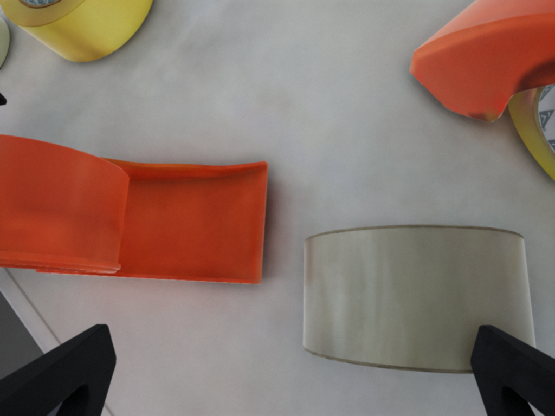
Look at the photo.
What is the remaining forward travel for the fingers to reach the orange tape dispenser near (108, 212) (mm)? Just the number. 61
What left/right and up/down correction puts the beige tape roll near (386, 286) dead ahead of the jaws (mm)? right 31, then up 2
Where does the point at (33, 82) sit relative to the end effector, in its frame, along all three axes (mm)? left 217, then up 34, then forward 261
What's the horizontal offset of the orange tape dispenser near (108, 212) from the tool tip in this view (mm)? left 74
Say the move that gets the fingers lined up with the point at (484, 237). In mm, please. right 63, then up 16
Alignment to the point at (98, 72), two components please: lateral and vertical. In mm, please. left 151, then up 43
